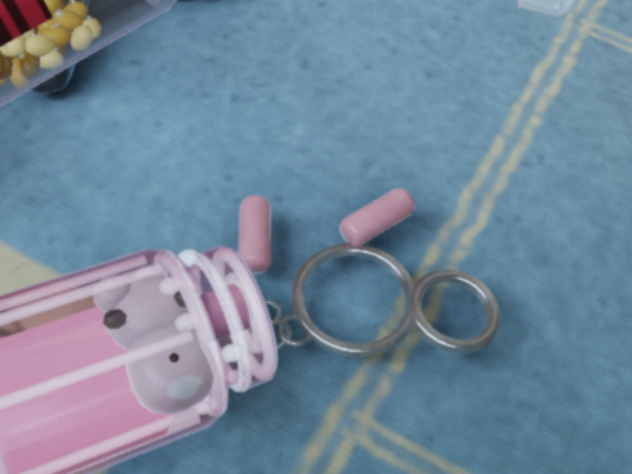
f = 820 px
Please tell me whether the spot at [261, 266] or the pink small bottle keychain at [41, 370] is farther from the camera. The spot at [261, 266]
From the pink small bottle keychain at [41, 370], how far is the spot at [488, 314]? 8.6 cm
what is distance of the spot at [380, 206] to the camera 17.1 cm
